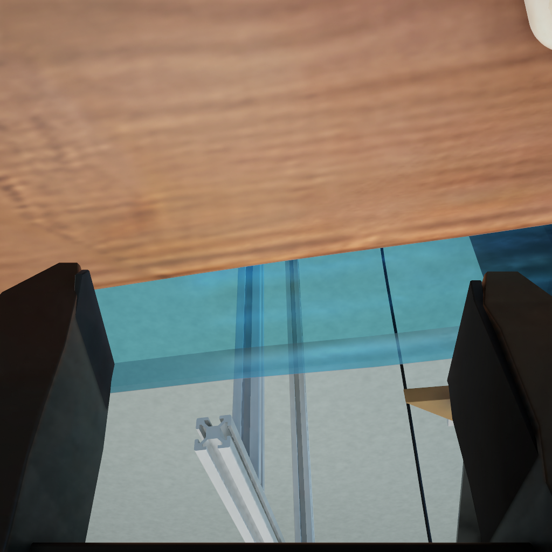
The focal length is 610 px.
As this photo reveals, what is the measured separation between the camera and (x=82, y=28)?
0.469ft

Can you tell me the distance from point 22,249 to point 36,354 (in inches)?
5.18

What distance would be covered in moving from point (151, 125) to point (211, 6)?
0.036 meters

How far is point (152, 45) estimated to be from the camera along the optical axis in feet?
0.479

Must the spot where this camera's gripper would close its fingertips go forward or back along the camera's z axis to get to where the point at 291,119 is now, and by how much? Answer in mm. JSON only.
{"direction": "forward", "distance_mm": 68}

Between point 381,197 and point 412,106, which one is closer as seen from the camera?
point 412,106

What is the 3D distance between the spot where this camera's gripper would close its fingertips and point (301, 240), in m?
0.101

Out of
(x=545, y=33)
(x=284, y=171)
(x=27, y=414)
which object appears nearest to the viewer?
(x=27, y=414)

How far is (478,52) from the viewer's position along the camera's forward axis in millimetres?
149

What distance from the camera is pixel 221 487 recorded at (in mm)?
361

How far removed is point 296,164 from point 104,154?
0.053 meters

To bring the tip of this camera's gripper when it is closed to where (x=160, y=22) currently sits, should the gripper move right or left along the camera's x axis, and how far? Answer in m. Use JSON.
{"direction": "left", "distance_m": 0.027}

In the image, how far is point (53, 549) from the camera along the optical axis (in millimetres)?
62

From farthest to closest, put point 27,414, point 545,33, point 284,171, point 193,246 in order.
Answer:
point 193,246, point 284,171, point 545,33, point 27,414

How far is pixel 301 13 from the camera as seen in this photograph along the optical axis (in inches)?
5.56

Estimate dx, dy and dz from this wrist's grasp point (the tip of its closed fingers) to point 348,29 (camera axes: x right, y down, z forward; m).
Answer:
(0.017, -0.064, 0.051)

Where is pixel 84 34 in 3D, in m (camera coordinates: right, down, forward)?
(-0.045, -0.057, 0.144)

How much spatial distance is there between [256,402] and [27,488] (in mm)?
383

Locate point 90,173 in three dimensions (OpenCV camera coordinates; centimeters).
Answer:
(-5.2, -2.9, 17.3)

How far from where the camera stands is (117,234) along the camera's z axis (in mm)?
189

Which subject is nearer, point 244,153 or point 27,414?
point 27,414

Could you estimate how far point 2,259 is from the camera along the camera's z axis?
0.196 metres

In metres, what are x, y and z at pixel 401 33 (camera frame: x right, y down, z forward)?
(0.030, -0.057, 0.145)

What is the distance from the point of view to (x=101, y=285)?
20.6 cm

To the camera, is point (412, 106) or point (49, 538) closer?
point (49, 538)

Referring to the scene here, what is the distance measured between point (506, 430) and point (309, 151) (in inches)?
4.42

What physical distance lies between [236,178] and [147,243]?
0.038 m
